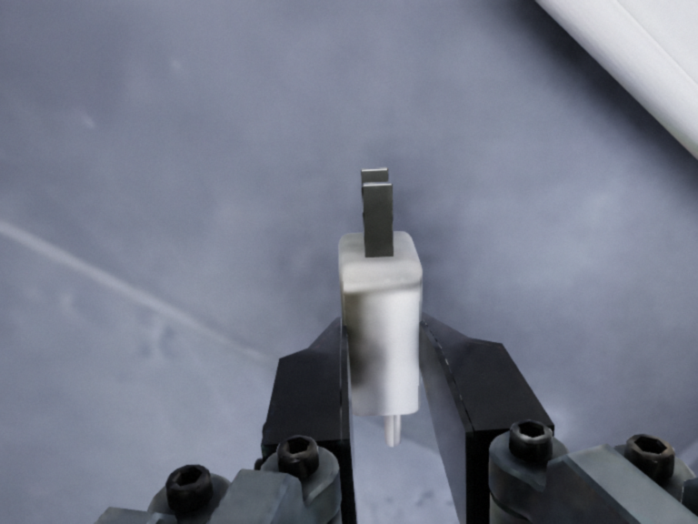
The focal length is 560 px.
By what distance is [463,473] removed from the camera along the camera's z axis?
0.268 feet

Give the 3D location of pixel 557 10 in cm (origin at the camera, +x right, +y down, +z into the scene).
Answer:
(5.4, -6.5, 14.3)

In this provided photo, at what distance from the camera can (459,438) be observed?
83 mm

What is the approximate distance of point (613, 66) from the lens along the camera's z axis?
15.1cm

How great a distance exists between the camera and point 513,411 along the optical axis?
81mm

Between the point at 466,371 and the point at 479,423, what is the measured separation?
0.59 inches

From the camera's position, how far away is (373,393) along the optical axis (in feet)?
0.431

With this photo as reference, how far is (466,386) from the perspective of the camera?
8.9cm

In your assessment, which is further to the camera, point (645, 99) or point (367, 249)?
point (645, 99)

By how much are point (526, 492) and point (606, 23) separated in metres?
0.105

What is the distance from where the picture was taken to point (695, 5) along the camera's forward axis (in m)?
0.109

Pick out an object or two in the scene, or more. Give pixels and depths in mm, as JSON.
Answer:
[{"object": "slim white charger", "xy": [394, 269], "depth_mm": 116}]

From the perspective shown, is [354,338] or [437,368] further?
[354,338]

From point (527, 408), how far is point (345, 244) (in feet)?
0.195

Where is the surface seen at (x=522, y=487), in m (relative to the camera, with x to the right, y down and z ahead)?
(0.021, 0.027, 0.066)

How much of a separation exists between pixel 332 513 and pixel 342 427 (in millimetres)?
13

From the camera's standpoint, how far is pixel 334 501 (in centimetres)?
6.8

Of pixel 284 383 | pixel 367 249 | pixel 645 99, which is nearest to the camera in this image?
pixel 284 383
